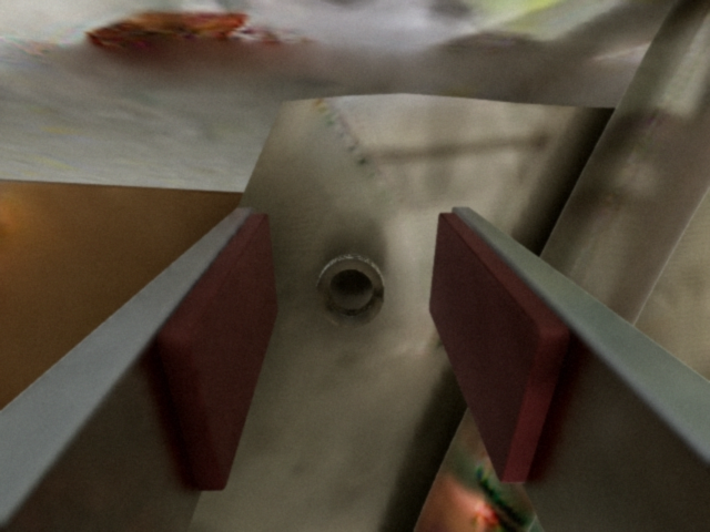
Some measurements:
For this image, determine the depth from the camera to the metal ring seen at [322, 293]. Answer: 9.3 centimetres.
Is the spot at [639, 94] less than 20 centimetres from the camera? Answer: Yes
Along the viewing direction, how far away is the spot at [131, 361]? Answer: 3.0 centimetres, roughly.
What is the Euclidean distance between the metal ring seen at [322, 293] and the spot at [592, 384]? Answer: That's roughly 6.8 centimetres.
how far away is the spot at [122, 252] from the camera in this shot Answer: Estimated at 10.4 centimetres.
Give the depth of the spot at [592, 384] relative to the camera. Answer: 3.2 centimetres, roughly.
